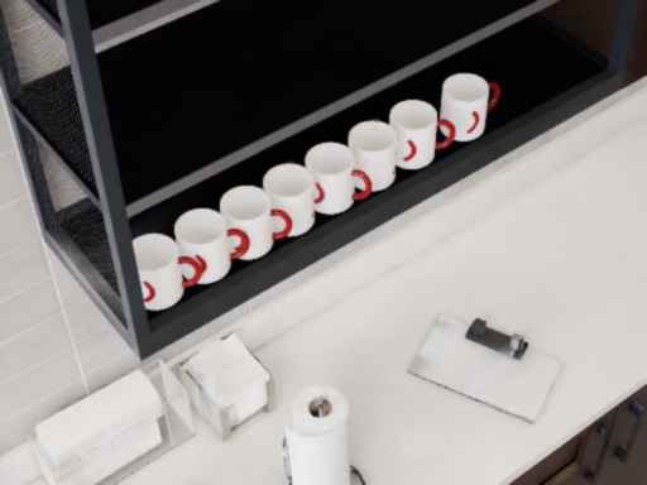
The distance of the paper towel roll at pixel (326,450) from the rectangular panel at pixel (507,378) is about 1.9 feet.
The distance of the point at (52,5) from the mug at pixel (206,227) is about 1.8 feet.
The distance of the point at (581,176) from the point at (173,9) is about 5.7 feet.
